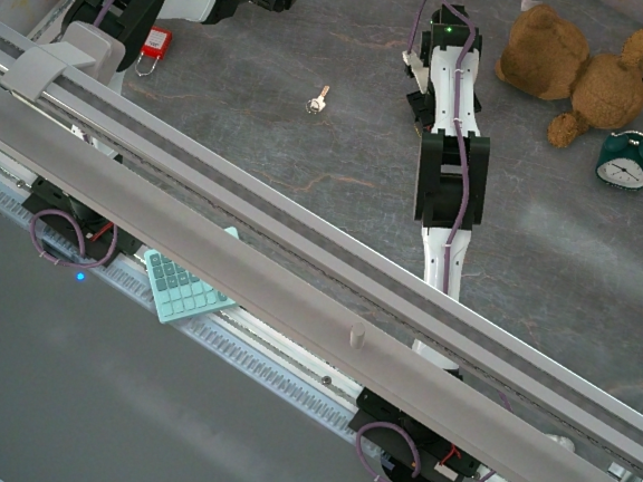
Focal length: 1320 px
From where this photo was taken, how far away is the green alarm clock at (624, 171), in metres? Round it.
The estimated depth of the green alarm clock at (624, 171) from the camera is 2.0m.
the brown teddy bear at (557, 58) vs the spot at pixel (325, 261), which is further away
As for the brown teddy bear at (557, 58) and the spot at pixel (325, 261), the farther away is the brown teddy bear at (557, 58).
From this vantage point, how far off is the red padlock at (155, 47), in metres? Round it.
The distance from the camera to the red padlock at (155, 47) is 2.1m.
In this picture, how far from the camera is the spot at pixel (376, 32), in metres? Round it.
The distance from the camera to the spot at pixel (376, 32) is 2.2m.
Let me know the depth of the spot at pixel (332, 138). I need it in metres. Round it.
The camera is separated from the spot at pixel (332, 138) by 2.1m.
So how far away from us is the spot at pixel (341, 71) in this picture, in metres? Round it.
The distance between the lens and the spot at pixel (341, 71) is 2.1m.
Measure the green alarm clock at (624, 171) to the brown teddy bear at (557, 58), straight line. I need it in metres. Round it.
The brown teddy bear at (557, 58) lies at a distance from the green alarm clock at (624, 171) of about 0.2m.
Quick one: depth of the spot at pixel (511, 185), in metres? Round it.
The spot at pixel (511, 185) appears at a camera distance of 2.1m.
